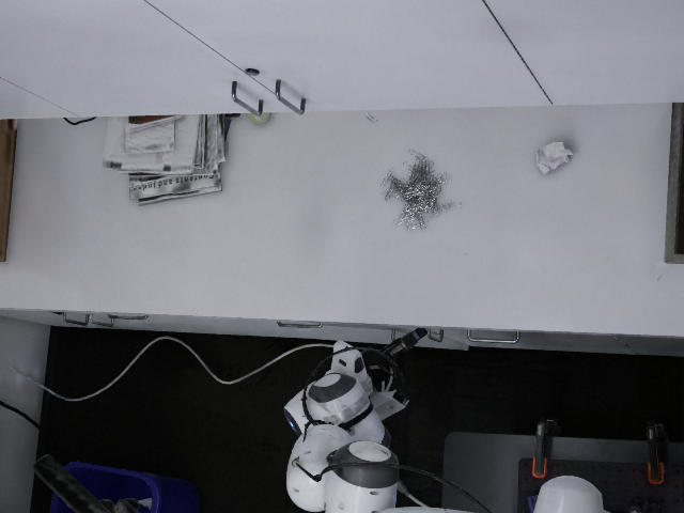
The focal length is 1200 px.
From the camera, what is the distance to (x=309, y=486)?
193.2cm

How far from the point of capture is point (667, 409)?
117.06 inches

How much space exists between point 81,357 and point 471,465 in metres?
1.635

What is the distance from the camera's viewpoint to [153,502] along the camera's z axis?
121.70 inches

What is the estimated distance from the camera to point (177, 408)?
344.5cm

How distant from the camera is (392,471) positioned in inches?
73.30

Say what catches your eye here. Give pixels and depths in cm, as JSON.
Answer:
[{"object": "crumpled white paper", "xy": [545, 161], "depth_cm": 228.1}]

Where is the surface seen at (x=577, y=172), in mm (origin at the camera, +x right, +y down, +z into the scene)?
(448, -160, 2283)

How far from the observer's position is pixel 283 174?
2.499m

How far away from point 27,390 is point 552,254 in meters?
1.771

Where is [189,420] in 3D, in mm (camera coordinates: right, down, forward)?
(-435, 468, 3426)

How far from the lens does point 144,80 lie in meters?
1.883

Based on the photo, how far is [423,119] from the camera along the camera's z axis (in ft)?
7.908

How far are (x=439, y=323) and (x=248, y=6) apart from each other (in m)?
0.977

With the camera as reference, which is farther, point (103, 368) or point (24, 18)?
point (103, 368)

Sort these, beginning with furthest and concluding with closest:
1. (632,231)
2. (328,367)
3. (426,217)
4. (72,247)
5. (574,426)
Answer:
(328,367)
(574,426)
(72,247)
(426,217)
(632,231)

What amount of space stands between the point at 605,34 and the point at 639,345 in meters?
1.313

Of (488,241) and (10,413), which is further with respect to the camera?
(10,413)
